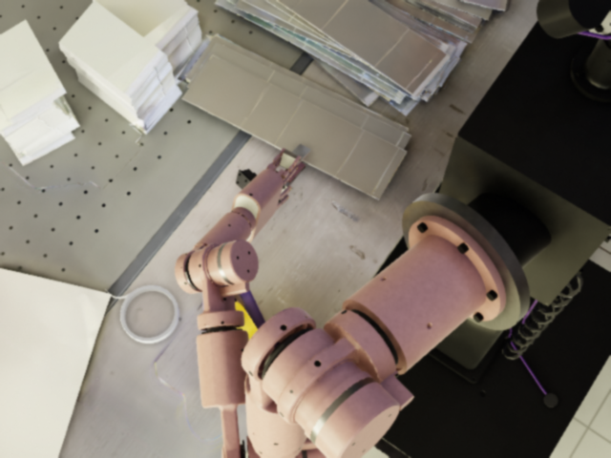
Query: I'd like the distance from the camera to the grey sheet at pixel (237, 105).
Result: around 152 cm
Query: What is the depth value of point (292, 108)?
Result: around 152 cm
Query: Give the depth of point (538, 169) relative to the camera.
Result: around 90 cm
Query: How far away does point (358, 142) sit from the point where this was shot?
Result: around 149 cm
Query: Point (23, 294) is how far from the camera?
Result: around 142 cm
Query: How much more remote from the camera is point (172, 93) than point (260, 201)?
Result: around 23 cm
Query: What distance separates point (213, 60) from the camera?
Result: around 155 cm
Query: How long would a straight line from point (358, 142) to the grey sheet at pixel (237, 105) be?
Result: around 21 cm
